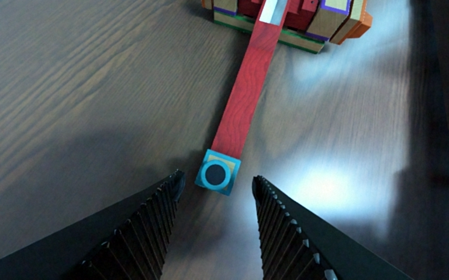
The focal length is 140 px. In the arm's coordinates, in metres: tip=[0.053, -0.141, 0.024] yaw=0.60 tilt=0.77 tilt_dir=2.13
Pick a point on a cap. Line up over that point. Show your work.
Cap: at (358, 16)
Spot straight below the gripper: (218, 177)
Error right in the image ~ 0.143 m
Error up in the image ~ 0.181 m
Image right, in the arm's axes = (cos(yaw), sin(yaw)) = (cos(0.60), sin(0.60)) = (0.825, 0.565)
Image up, in the arm's axes = (-sin(yaw), cos(yaw)) = (-0.565, 0.825)
Move = error right * image right + error up * image up = 0.143 * (0.825, 0.565) + 0.181 * (-0.565, 0.825) = (0.016, 0.230) m
Target = tip + move = (0.053, -0.141) + (0.016, 0.230) = (0.069, 0.089) m
Distance to move = sqrt(0.016**2 + 0.230**2) = 0.231 m
Lined up before moving (within 0.02 m)? 0.231 >= 0.02, so no
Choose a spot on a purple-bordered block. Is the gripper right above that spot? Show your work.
Purple-bordered block: at (325, 21)
Spot straight below the gripper: (218, 177)
Error right in the image ~ 0.114 m
Error up in the image ~ 0.185 m
Image right, in the arm's axes = (cos(yaw), sin(yaw)) = (cos(0.60), sin(0.60)) = (0.825, 0.565)
Image up, in the arm's axes = (-sin(yaw), cos(yaw)) = (-0.565, 0.825)
Move = error right * image right + error up * image up = 0.114 * (0.825, 0.565) + 0.185 * (-0.565, 0.825) = (-0.010, 0.217) m
Target = tip + move = (0.053, -0.141) + (-0.010, 0.217) = (0.043, 0.076) m
Distance to move = sqrt((-0.010)**2 + 0.217**2) = 0.217 m
Lined up (within 0.02 m)? 0.217 >= 0.02, so no
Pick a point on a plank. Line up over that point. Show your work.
Plank: at (238, 128)
Spot straight below the gripper: (218, 177)
Error right in the image ~ 0.017 m
Error up in the image ~ 0.050 m
Image right, in the arm's axes = (cos(yaw), sin(yaw)) = (cos(0.60), sin(0.60)) = (0.825, 0.565)
Image up, in the arm's axes = (-sin(yaw), cos(yaw)) = (-0.565, 0.825)
Move = error right * image right + error up * image up = 0.017 * (0.825, 0.565) + 0.050 * (-0.565, 0.825) = (-0.014, 0.051) m
Target = tip + move = (0.053, -0.141) + (-0.014, 0.051) = (0.039, -0.090) m
Distance to move = sqrt((-0.014)**2 + 0.051**2) = 0.053 m
Lined up before moving (within 0.02 m)? 0.053 >= 0.02, so no
